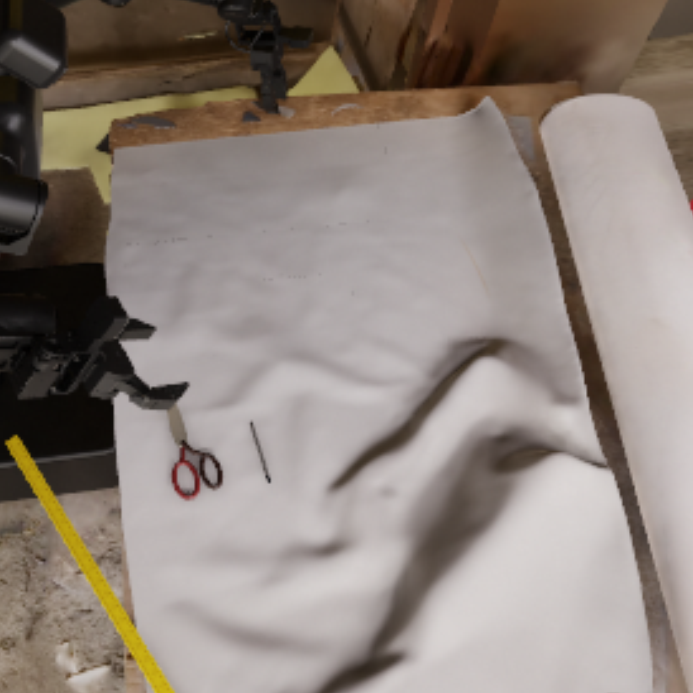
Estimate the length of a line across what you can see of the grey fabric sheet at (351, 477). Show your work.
Real size ≈ 87.3 cm
Opposite edges: (124, 539), (588, 414)
Size in pixels = √((588 - 124)² + (539 - 414)²) = 481 px
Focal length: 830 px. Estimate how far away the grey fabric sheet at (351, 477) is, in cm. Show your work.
Distance = focal length × real size / size in pixels = 830 × 87.3 / 481 = 150.6 cm
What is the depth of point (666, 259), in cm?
166.1
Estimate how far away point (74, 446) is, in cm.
199.0
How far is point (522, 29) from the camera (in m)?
2.193
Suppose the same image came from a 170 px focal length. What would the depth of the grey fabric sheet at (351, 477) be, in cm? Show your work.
Distance = focal length × real size / size in pixels = 170 × 87.3 / 481 = 30.9 cm
